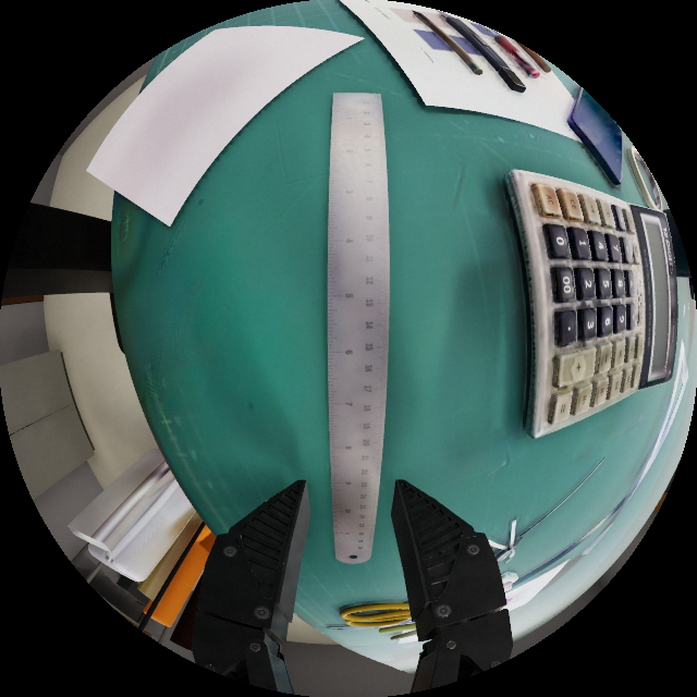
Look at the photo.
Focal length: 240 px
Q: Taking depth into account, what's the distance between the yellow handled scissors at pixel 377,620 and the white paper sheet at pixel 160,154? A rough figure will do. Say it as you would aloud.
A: fifty-one centimetres
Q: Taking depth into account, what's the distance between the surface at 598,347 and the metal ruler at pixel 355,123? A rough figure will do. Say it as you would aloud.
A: nineteen centimetres
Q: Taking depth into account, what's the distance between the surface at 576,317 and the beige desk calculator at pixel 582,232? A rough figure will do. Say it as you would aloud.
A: five centimetres
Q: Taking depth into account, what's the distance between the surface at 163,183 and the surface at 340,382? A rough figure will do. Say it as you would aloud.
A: sixteen centimetres
